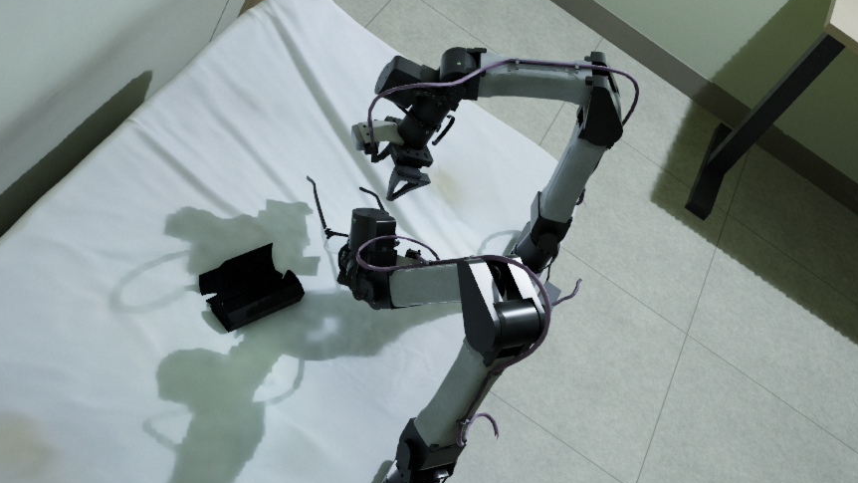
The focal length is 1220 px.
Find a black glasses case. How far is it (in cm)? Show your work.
Pixel: (235, 286)
Edges: (236, 256), (263, 317)
Apparent size = √((263 - 236)² + (317 - 256)²) = 67 px
Physical size ≈ 10.9 cm
Depth = focal length · physical size / apparent size = 1220 · 10.9 / 67 = 198.5 cm
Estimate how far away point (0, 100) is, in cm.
190.4
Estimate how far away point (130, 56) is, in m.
2.401
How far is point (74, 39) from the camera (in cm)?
203.7
